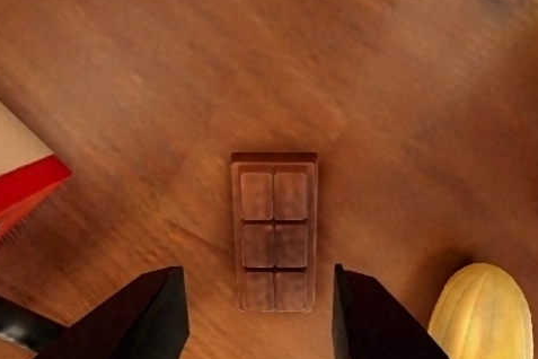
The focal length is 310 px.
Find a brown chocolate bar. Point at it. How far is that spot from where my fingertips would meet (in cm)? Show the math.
Where the fingertips would meet: pixel (261, 290), depth ≈ 9.3 cm
Brown chocolate bar: pixel (284, 221), depth ≈ 11.4 cm
Forward = object depth - fingertip depth = 11.4 - 9.3 = 2.1 cm
Right of the fingertips ≈ 0.7 cm
Down from the fingertips ≈ -1.6 cm
Straight-line distance = √(forward² + right² + down²) = √(2.1² + 0.7² + (-1.6)²) = 2.7 cm
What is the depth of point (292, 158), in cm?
11.1
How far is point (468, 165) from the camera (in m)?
0.117
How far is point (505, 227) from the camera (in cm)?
12.4
